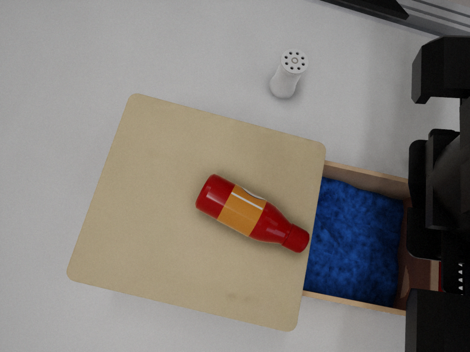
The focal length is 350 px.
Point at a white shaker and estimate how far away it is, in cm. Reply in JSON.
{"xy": [297, 60], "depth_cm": 35.9}
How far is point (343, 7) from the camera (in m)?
0.455
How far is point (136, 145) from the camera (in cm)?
26.7
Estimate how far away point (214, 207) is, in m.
0.235
